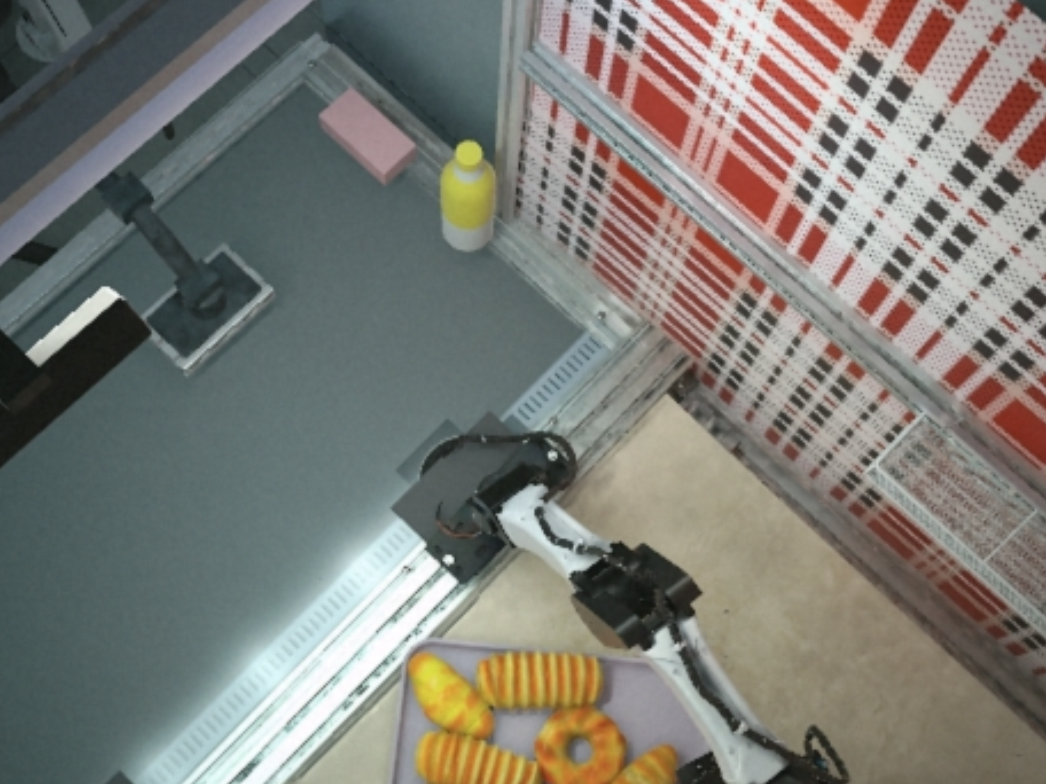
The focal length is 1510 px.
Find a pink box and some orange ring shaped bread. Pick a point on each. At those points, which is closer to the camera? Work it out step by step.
Pink box: at (372, 138), depth ~ 194.8 cm
Orange ring shaped bread: at (597, 737), depth ~ 176.1 cm
Depths: 176.1 < 194.8
Closer: orange ring shaped bread
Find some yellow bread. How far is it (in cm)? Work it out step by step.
Location: (441, 679)
Edges: (410, 661), (487, 737)
Size in the image = sqrt((487 - 410)**2 + (737 - 661)**2) = 108 px
True size ~ 12.5 cm
Distance = focal length * true size / size in the image = 1510 * 12.5 / 108 = 174.8 cm
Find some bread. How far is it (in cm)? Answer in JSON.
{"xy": [471, 762], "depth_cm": 172.6}
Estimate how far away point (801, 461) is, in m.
1.928
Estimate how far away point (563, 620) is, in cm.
182.2
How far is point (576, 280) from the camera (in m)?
1.952
